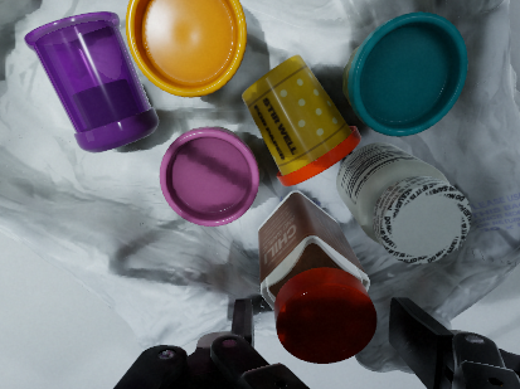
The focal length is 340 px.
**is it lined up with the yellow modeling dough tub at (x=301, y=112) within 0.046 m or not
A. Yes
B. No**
B. No

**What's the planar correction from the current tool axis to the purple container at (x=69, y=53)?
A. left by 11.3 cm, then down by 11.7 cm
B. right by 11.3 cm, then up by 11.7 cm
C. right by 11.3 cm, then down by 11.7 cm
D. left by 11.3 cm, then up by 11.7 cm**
D. left by 11.3 cm, then up by 11.7 cm

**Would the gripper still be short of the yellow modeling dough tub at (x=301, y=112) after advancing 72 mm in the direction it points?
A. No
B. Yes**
A. No

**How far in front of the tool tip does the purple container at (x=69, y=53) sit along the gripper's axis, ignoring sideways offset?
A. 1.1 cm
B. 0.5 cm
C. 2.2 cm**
C. 2.2 cm

